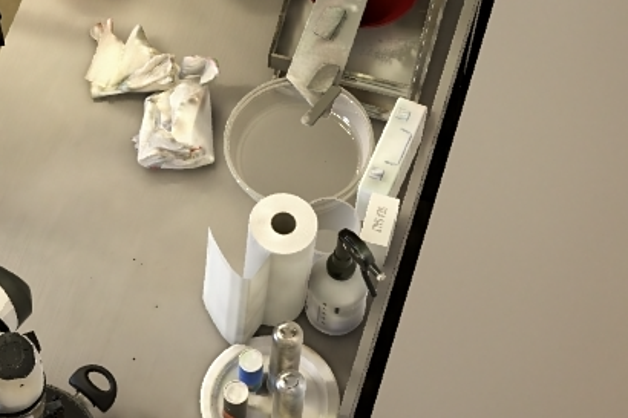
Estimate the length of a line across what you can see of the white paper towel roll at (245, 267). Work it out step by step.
True size ≈ 17.0 cm
Opposite edges: (206, 264), (310, 274)
Size in the image = sqrt((310 - 206)^2 + (274 - 264)^2) = 104 px
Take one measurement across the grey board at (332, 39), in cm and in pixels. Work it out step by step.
True size ≈ 9.3 cm
Opposite edges: (303, 29), (352, 47)
Size in the image = sqrt((352 - 303)^2 + (47 - 29)^2) = 52 px
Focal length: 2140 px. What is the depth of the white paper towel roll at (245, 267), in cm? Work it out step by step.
Distance = focal length * true size / size in the image = 2140 * 17.0 / 104 = 349.8 cm
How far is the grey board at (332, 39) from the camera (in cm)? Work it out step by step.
Distance = focal length * true size / size in the image = 2140 * 9.3 / 52 = 382.7 cm
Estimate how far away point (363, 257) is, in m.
3.368
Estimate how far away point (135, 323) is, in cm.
362.4
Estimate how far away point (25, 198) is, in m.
3.733
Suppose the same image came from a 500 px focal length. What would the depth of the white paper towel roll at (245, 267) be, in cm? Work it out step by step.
Distance = focal length * true size / size in the image = 500 * 17.0 / 104 = 81.7 cm
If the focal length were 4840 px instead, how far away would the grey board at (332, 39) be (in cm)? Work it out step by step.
Distance = focal length * true size / size in the image = 4840 * 9.3 / 52 = 865.6 cm
